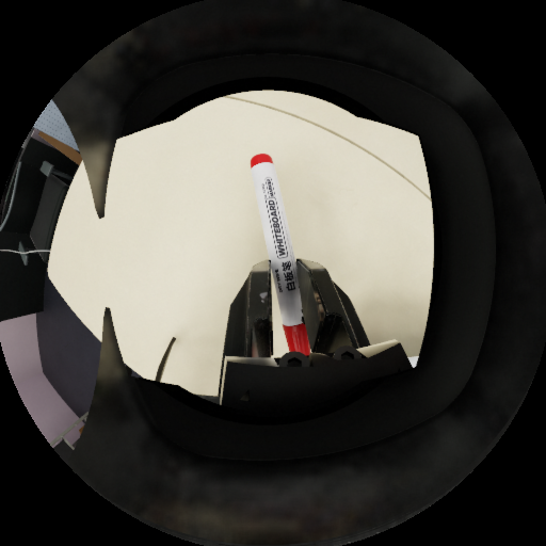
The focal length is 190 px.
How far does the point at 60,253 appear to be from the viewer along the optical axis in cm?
19.1

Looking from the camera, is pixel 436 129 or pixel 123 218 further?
pixel 123 218

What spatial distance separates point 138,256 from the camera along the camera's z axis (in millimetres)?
190

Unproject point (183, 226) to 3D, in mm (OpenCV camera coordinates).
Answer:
(-95, -49, 188)

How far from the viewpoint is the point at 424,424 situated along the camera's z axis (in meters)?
0.014

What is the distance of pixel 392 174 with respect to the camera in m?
0.182

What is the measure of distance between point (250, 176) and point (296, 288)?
14.0 centimetres

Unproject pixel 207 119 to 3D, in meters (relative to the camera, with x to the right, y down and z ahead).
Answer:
(-0.083, -0.193, 0.181)

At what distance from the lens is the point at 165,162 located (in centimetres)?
18.4

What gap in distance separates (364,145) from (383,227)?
10.5 cm

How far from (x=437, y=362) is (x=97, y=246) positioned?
31.8 centimetres

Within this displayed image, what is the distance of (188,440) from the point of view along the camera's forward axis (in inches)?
0.51

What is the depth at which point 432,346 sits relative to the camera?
0.012 metres

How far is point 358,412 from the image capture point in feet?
0.042

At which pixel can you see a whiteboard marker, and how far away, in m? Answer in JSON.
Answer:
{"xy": [289, 278], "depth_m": 0.104}

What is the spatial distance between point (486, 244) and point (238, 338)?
0.212 feet

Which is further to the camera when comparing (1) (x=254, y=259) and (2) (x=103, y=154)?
(1) (x=254, y=259)

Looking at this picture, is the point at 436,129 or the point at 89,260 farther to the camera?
the point at 89,260
